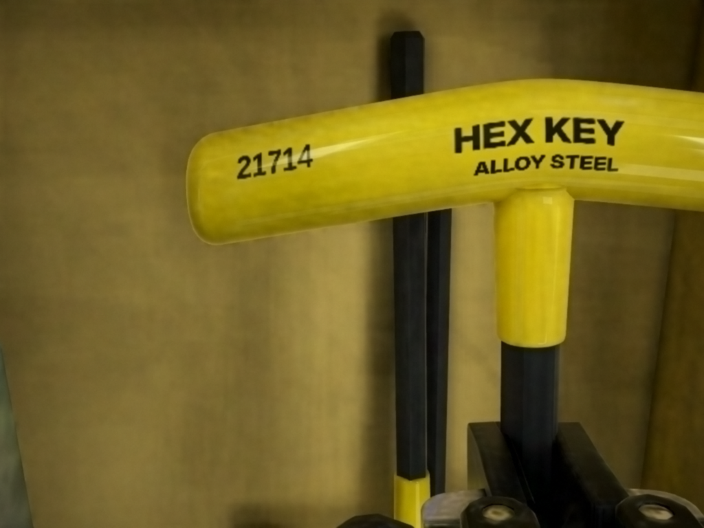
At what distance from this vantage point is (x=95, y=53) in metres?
0.242

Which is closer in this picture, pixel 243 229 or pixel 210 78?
pixel 243 229

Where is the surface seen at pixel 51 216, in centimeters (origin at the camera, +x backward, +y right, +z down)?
(-25.9, -10.3, -1.6)

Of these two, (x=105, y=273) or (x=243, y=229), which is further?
(x=105, y=273)

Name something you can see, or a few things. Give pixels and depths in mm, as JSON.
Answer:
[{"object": "yellow hex key", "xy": [646, 155], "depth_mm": 131}]

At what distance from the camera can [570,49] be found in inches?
9.72

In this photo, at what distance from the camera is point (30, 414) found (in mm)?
283

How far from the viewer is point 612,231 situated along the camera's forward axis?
10.54 inches

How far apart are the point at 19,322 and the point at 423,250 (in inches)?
5.78

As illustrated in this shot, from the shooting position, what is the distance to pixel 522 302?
142 millimetres

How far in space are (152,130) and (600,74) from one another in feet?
0.491

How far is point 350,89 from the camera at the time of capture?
0.249 metres

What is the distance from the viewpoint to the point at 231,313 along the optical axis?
0.895 ft

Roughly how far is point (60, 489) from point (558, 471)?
0.218 m

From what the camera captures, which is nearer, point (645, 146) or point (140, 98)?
point (645, 146)

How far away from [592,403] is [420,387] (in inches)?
2.97

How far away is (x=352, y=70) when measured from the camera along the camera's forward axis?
0.247m

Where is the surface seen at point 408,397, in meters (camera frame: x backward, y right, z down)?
(-0.261, 0.019, 0.046)
